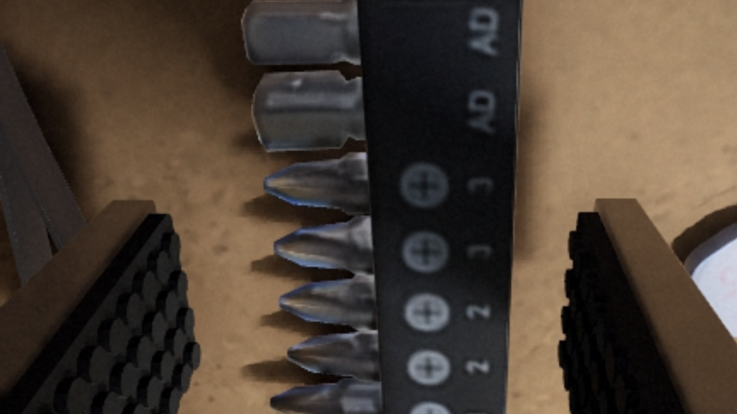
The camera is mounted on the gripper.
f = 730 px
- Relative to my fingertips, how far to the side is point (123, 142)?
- 0.032 metres to the left
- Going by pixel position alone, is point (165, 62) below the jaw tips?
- no
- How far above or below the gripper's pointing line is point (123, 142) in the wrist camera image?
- 0.012 metres up
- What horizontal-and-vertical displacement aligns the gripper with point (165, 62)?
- 0.025 metres to the left; 0.022 metres up
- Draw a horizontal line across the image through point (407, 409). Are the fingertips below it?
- no
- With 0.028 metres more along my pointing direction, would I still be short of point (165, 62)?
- no
